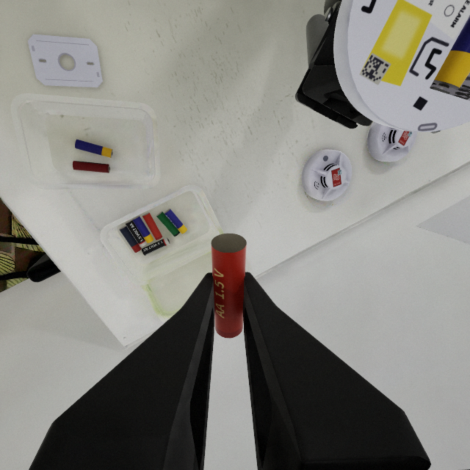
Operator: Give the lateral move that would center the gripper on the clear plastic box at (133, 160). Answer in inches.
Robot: left by 5.9 in
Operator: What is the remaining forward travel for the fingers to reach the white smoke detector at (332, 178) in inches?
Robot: approx. 14.2 in
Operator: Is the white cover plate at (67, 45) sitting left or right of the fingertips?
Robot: left
